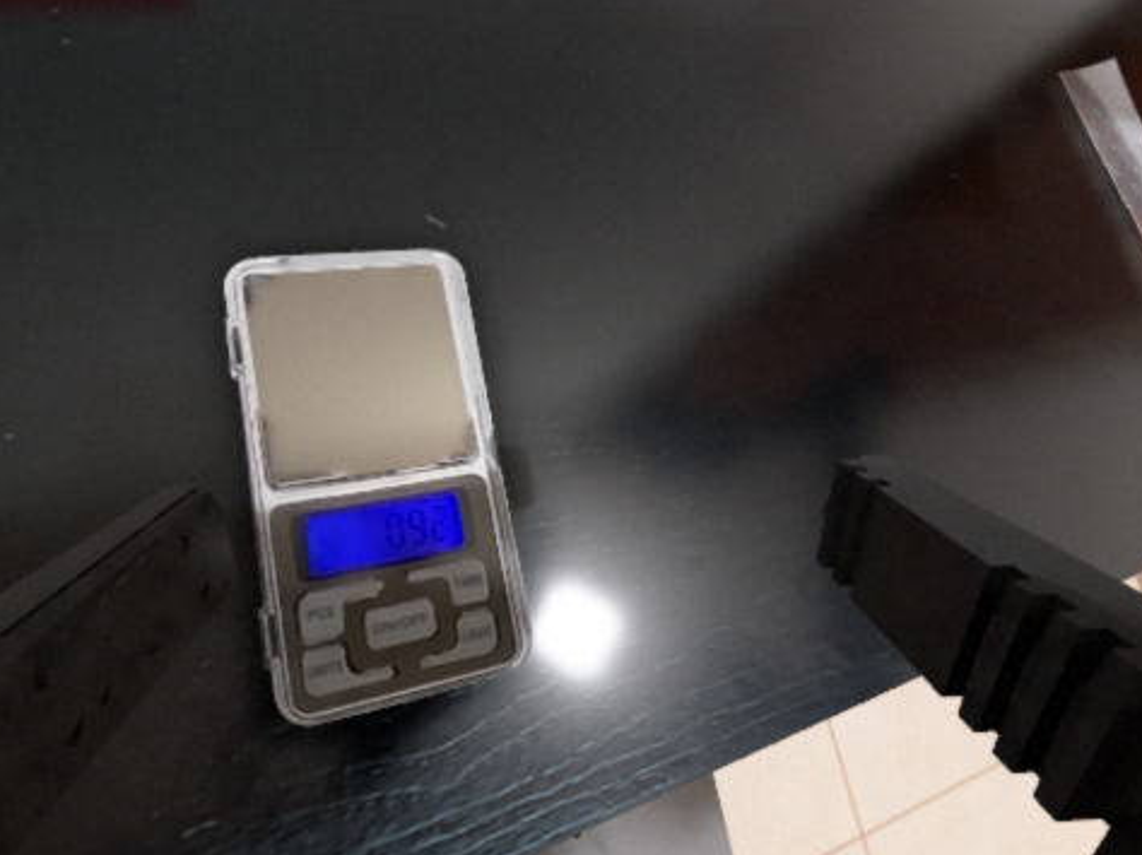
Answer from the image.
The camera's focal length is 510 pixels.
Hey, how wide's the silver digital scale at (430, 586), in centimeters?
6.1cm

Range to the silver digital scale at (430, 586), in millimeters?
125mm

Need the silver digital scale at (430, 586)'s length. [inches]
4.5in

